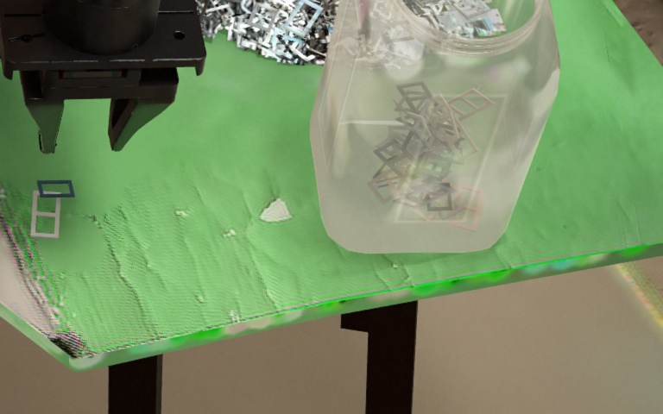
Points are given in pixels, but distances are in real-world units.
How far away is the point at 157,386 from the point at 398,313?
0.527 ft

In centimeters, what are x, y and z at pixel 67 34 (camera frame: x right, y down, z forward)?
(-12.9, -8.4, 125.7)

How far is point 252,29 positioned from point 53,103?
0.25 m

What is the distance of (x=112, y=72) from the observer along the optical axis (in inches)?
49.91

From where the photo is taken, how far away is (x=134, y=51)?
1.27 meters

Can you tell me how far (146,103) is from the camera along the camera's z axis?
129.2cm

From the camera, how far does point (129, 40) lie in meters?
1.26

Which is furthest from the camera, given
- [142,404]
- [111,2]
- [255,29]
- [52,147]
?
[142,404]

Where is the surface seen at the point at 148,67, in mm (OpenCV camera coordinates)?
(-90, -69, 1270)

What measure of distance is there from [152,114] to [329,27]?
9.20 inches

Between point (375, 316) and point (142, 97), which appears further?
point (375, 316)

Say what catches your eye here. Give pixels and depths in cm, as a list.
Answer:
- clear plastic jar (483,76): 129.8 cm

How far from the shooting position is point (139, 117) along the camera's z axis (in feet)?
4.30

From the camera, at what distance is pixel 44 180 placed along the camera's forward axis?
1412mm

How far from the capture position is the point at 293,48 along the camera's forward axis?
1.50 meters

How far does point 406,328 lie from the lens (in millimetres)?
1642

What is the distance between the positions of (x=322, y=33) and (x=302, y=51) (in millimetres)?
18

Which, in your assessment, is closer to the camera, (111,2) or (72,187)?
(111,2)
